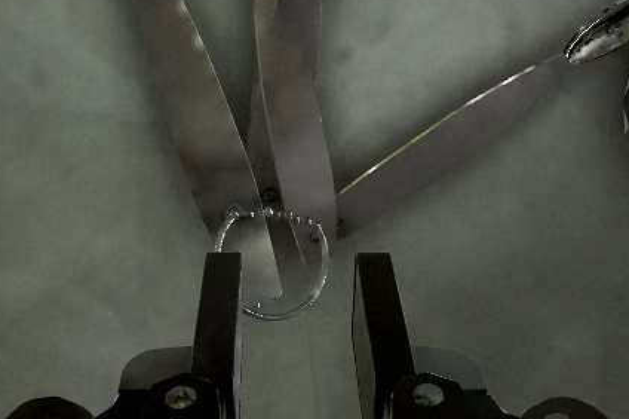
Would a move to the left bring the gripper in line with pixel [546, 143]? no
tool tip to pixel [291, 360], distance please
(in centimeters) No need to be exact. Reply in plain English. From the end effector fingertips to pixel [291, 360] it is 8 centimetres.
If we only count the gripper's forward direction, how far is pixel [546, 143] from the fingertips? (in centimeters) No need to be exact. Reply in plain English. Looking down the gripper's axis, the fingertips are behind pixel [546, 143] by 6 centimetres.
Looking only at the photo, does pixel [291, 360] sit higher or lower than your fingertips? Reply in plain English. In the photo, pixel [291, 360] appears lower than the fingertips.
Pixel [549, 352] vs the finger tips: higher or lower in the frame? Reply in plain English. In the frame, pixel [549, 352] appears lower than the finger tips.
